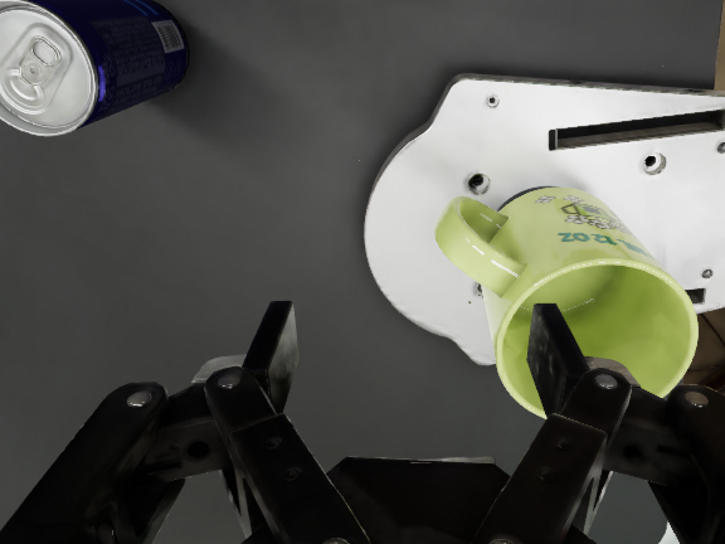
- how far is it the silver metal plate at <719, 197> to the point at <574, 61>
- 11.6 centimetres
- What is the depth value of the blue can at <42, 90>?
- 24.3 centimetres
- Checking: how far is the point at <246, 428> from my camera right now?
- 11.2 centimetres
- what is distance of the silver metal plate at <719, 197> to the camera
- 31.4 centimetres
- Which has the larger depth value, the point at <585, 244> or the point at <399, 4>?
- the point at <399, 4>
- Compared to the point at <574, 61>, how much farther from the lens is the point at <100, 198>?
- 6.5 centimetres
